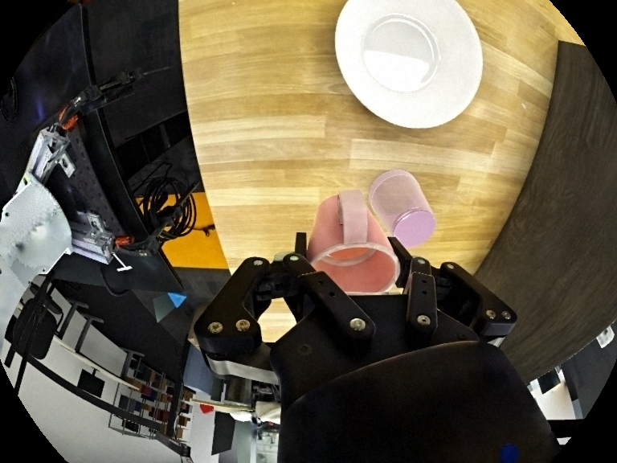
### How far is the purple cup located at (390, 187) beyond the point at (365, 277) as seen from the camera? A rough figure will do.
0.09 m

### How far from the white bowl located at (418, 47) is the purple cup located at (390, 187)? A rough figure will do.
0.17 m

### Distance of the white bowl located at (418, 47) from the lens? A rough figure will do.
0.17 m

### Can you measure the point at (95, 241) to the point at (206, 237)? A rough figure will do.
1.04 m

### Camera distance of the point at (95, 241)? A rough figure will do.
0.29 m

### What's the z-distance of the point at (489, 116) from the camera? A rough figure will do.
0.22 m

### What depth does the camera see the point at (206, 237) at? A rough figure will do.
1.30 m

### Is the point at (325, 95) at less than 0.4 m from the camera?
yes

